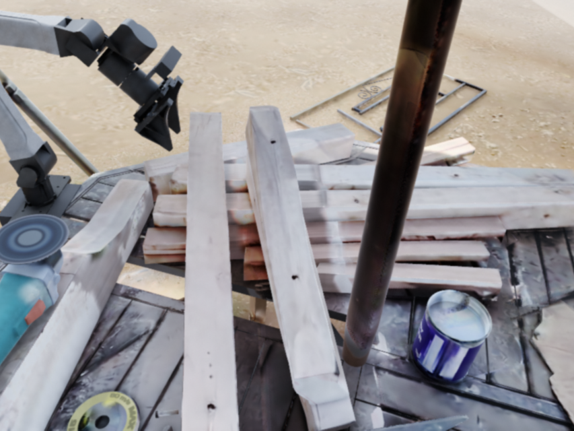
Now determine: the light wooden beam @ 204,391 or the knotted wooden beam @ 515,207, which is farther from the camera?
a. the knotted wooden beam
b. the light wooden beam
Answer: a
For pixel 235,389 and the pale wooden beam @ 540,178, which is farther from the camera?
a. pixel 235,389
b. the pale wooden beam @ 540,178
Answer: b
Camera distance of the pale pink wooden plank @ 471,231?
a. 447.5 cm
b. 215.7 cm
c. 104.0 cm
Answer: c
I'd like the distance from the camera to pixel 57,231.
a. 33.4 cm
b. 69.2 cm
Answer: b
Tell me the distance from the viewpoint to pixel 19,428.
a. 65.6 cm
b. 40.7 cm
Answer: a
